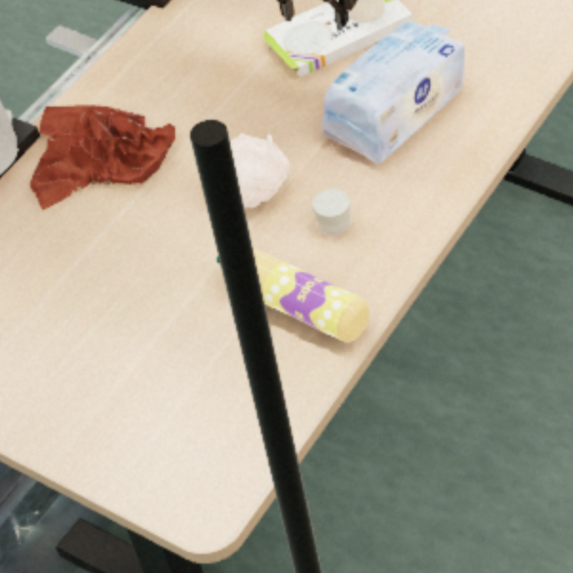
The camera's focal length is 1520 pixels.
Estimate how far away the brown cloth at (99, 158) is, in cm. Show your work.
Physical span ~ 19.4 cm
Endpoints: (41, 158), (165, 158)
Span in pixels = 165 - 41 = 124 px
Distance from the camera = focal length * physical span / span in pixels = 1520 * 19.4 / 124 = 237.8 cm
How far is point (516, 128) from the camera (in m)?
2.331
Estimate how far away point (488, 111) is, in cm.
235.8
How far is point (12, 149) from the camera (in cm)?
228.9
